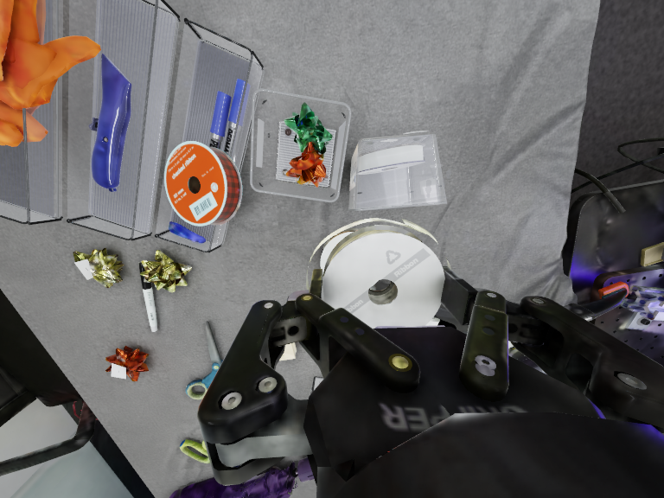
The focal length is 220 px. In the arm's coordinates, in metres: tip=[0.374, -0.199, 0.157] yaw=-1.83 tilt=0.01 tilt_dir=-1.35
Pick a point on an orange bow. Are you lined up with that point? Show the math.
Orange bow: pixel (303, 162)
Where the gripper would land: (352, 224)
Error right in the image: about -0.064 m
Error up in the image: about 0.086 m
Image right, in the arm's axes = (cos(yaw), sin(yaw)) = (cos(-1.83), sin(-1.83)) = (-0.256, -0.967)
Image up, in the arm's axes = (-sin(yaw), cos(yaw)) = (0.967, -0.256)
Move = error right * image right + error up * image up = -0.064 * (-0.256, -0.967) + 0.086 * (0.967, -0.256) = (0.100, 0.040) m
New position = tip + move = (0.374, -0.199) + (0.100, 0.040) = (0.474, -0.159) m
Length of the move = sqrt(0.100^2 + 0.040^2) = 0.108 m
Lined up (within 0.02 m)? 0.108 >= 0.02, so no
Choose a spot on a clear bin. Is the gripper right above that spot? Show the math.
Clear bin: pixel (376, 163)
Where the gripper would land: (352, 224)
Error right in the image: about 0.014 m
Error up in the image: about 0.082 m
Image right, in the arm's axes = (cos(yaw), sin(yaw)) = (cos(-1.83), sin(-1.83)) = (-0.256, -0.967)
Image up, in the arm's axes = (-sin(yaw), cos(yaw)) = (0.967, -0.256)
Move = error right * image right + error up * image up = 0.014 * (-0.256, -0.967) + 0.082 * (0.967, -0.256) = (0.076, -0.035) m
New position = tip + move = (0.374, -0.199) + (0.076, -0.035) = (0.450, -0.234) m
Length of the move = sqrt(0.076^2 + (-0.035)^2) = 0.084 m
Lined up (within 0.02 m)? 0.084 >= 0.02, so no
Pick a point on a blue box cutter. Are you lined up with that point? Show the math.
Blue box cutter: pixel (111, 148)
Where the gripper would land: (352, 224)
Error right in the image: about -0.282 m
Error up in the image: about 0.104 m
Image right, in the arm's axes = (cos(yaw), sin(yaw)) = (cos(-1.83), sin(-1.83)) = (-0.256, -0.967)
Image up, in the arm's axes = (-sin(yaw), cos(yaw)) = (0.967, -0.256)
Move = error right * image right + error up * image up = -0.282 * (-0.256, -0.967) + 0.104 * (0.967, -0.256) = (0.173, 0.246) m
New position = tip + move = (0.374, -0.199) + (0.173, 0.246) = (0.547, 0.047) m
Length of the move = sqrt(0.173^2 + 0.246^2) = 0.301 m
Lined up (within 0.02 m)? 0.301 >= 0.02, so no
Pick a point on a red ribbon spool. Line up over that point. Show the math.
Red ribbon spool: pixel (198, 175)
Where the gripper would land: (352, 224)
Error right in the image: about -0.190 m
Error up in the image: about 0.074 m
Image right, in the arm's axes = (cos(yaw), sin(yaw)) = (cos(-1.83), sin(-1.83)) = (-0.256, -0.967)
Image up, in the arm's axes = (-sin(yaw), cos(yaw)) = (0.967, -0.256)
Move = error right * image right + error up * image up = -0.190 * (-0.256, -0.967) + 0.074 * (0.967, -0.256) = (0.120, 0.165) m
New position = tip + move = (0.374, -0.199) + (0.120, 0.165) = (0.494, -0.034) m
Length of the move = sqrt(0.120^2 + 0.165^2) = 0.204 m
Lined up to begin with (within 0.02 m)? 0.204 >= 0.02, so no
